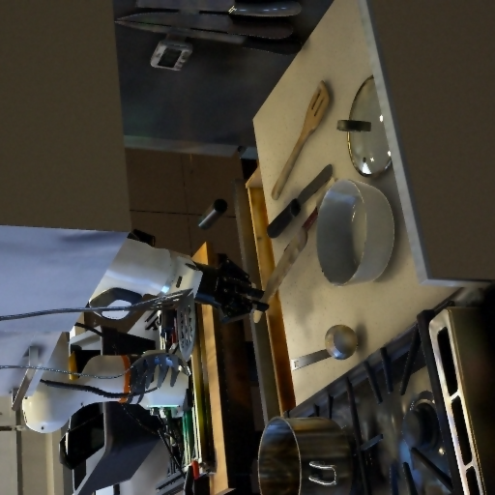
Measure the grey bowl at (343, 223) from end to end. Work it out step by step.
Physical span ≈ 16.7 cm
Edge pixels: (355, 181), (355, 285)
Span in the image = 285 - 181 = 104 px
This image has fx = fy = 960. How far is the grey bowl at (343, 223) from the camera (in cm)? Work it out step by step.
Distance from the camera = focal length × physical span / span in the image = 960 × 16.7 / 104 = 154.2 cm
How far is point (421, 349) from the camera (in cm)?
142.2
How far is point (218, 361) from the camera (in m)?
2.306
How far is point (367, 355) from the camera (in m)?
1.601
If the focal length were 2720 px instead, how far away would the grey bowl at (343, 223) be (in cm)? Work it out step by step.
Distance from the camera = focal length × physical span / span in the image = 2720 × 16.7 / 104 = 436.8 cm
